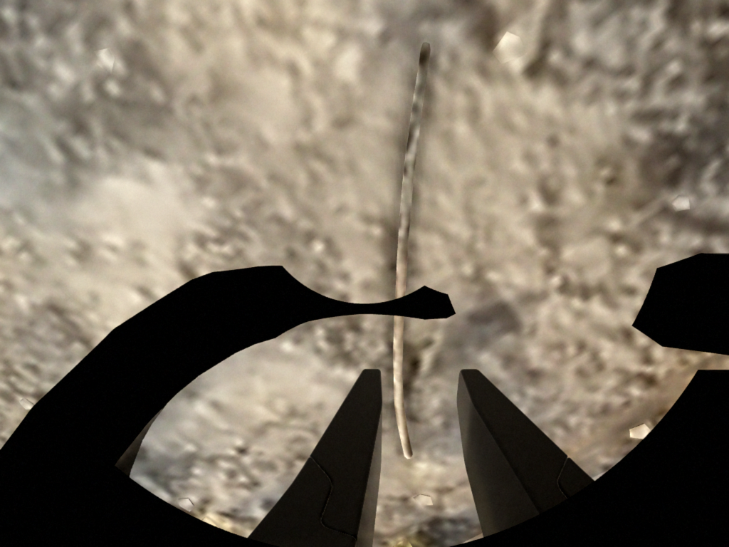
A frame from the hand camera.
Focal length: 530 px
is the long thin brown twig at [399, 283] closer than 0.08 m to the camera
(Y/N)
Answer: N
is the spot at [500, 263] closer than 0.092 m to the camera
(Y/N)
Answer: N
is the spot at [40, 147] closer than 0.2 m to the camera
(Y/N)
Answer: Y
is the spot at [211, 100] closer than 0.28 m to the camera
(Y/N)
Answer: Y
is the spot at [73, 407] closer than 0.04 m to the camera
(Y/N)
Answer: Y
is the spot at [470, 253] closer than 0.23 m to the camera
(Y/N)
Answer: Y
